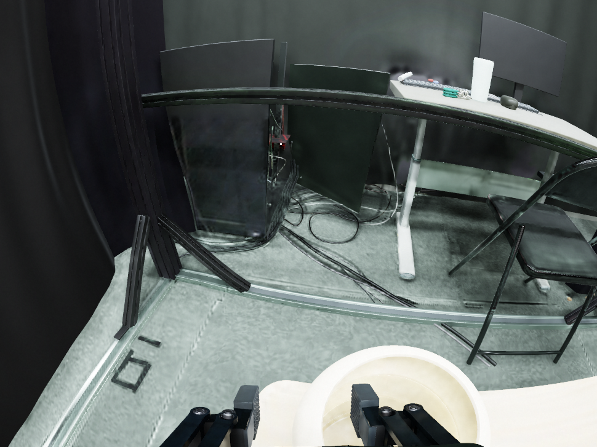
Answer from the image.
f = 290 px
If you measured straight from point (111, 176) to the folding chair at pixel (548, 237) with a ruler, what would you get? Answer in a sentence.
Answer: From point (111, 176) to the folding chair at pixel (548, 237) it is 158.0 cm.
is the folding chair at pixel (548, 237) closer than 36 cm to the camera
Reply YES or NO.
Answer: NO
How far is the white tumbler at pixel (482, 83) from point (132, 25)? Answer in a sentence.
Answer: Going straight from the white tumbler at pixel (482, 83) to point (132, 25) covers 120.6 cm.
